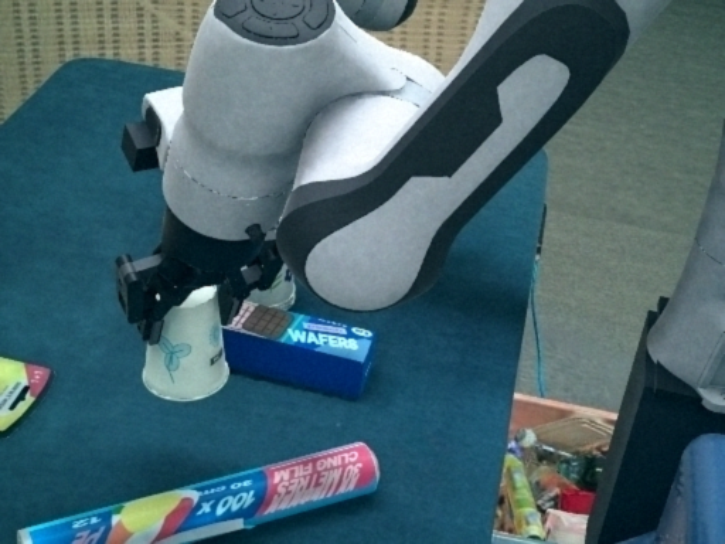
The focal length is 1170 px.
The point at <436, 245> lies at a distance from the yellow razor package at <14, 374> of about 58.5 centimeters.
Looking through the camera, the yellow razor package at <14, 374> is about 111.0 centimeters away.
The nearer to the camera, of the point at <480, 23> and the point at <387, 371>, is the point at <480, 23>.
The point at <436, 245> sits 67.1 centimeters from the camera.
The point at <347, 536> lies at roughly 99.2 centimeters from the camera.
